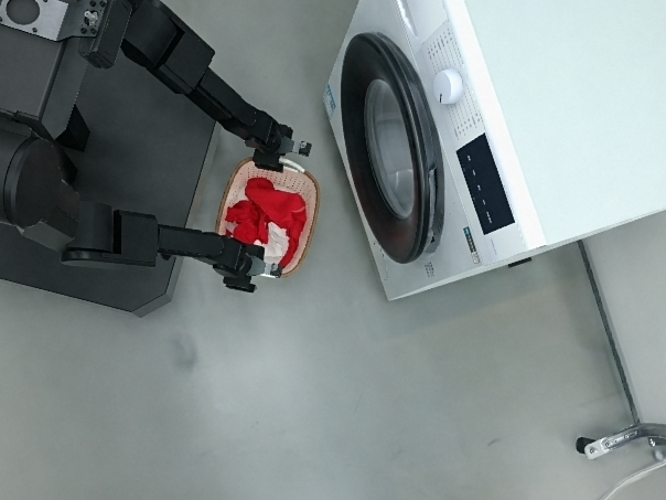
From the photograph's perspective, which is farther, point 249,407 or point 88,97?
point 249,407

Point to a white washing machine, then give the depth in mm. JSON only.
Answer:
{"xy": [489, 112], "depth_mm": 1080}

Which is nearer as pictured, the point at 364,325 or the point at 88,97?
the point at 88,97

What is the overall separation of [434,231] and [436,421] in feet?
2.250

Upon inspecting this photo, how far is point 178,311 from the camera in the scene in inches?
70.07

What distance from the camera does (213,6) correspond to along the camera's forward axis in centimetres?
193.5

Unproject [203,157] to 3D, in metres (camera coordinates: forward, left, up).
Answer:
(1.614, 0.306, 0.217)

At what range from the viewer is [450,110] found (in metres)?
1.151

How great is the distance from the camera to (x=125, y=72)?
161.5 cm

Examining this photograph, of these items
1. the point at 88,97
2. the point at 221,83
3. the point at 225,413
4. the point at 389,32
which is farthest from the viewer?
the point at 225,413

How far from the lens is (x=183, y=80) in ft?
4.455

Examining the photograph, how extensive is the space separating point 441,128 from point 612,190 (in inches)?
11.98

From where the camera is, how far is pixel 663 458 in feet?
6.387

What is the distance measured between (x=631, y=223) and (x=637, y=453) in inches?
28.31

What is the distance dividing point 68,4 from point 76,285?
0.780 meters

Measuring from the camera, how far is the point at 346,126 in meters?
1.617

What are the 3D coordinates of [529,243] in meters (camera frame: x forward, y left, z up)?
(1.057, -0.309, 0.010)

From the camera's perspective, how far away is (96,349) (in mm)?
1730
